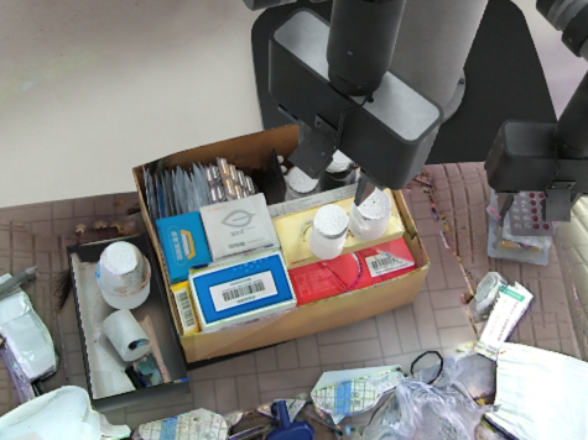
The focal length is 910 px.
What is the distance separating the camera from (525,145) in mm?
904

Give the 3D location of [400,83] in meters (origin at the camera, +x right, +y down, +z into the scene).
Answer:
(0.080, -0.103, 0.682)

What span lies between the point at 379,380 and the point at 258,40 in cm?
81.0

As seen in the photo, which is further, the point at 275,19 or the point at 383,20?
the point at 275,19

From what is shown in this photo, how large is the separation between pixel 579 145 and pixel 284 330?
1.162ft

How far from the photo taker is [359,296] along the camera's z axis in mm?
925

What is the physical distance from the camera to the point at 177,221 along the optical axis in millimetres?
949

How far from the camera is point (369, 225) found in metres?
0.91

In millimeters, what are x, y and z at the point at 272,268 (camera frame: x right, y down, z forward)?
(-21, 49, 913)

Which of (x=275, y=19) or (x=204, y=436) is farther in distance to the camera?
(x=275, y=19)

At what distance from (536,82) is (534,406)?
2.579ft

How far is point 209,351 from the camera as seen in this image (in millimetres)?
953

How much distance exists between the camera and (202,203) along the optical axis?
96.8cm

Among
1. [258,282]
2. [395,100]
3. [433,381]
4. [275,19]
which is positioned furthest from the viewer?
[275,19]

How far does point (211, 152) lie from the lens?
0.98m

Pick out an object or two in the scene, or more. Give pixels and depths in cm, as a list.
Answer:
- blue small box (181, 246): 93.7 cm
- white leaf print box (246, 219): 94.9 cm

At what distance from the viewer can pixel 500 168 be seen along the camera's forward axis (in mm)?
924

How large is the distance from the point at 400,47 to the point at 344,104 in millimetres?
716
